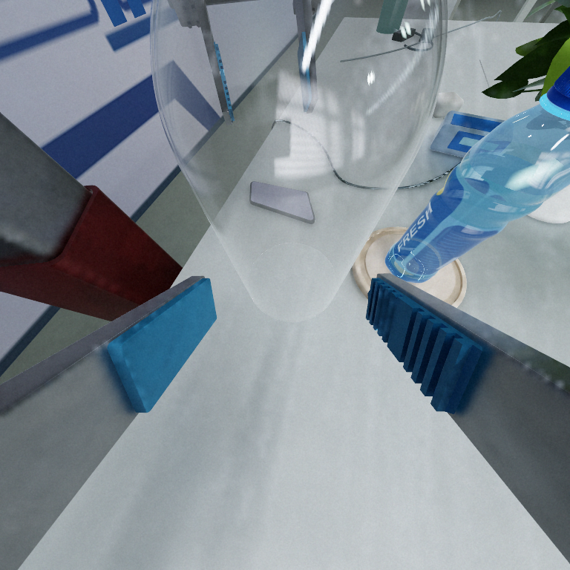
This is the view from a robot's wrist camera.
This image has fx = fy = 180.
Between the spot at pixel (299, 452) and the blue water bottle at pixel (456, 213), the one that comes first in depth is the blue water bottle at pixel (456, 213).
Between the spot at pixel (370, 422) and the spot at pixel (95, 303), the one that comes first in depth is the spot at pixel (370, 422).
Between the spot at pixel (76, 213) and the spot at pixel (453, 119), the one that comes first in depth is the spot at pixel (76, 213).
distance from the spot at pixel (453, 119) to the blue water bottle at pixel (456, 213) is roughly 43.1 centimeters
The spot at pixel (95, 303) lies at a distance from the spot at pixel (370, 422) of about 44.3 centimeters.
